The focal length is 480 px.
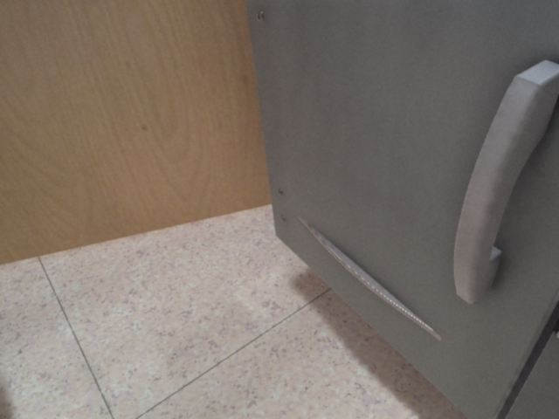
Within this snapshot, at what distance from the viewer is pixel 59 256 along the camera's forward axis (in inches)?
23.45

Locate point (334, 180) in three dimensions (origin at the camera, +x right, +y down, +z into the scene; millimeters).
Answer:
(39, -21, 343)

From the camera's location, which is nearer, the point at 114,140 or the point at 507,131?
the point at 507,131

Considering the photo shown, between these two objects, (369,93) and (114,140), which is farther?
(114,140)

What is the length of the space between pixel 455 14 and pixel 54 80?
0.39m

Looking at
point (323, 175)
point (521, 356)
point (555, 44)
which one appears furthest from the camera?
point (323, 175)

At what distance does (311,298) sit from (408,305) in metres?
0.19

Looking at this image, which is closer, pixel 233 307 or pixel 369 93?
pixel 369 93

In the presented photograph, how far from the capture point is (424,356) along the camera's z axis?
35.3 cm

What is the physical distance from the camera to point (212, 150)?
55.2 cm

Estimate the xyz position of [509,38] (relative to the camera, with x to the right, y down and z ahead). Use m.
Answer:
(0.089, -0.066, 0.185)

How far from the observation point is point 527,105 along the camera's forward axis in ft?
0.55

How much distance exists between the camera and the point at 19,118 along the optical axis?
47.4 centimetres

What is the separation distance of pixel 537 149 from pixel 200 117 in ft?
1.26

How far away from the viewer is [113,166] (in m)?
0.53

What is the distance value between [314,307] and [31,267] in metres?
0.35

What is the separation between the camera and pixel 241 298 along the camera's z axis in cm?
52.4

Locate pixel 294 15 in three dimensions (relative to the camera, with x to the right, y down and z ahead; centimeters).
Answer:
(0.9, -11.9, 29.1)

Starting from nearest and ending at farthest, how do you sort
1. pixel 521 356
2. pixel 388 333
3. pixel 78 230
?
pixel 521 356 → pixel 388 333 → pixel 78 230

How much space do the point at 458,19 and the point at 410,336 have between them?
0.23 meters

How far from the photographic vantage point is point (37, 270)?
22.89 inches

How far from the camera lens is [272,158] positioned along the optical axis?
0.41 m

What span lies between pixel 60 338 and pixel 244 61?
1.149ft
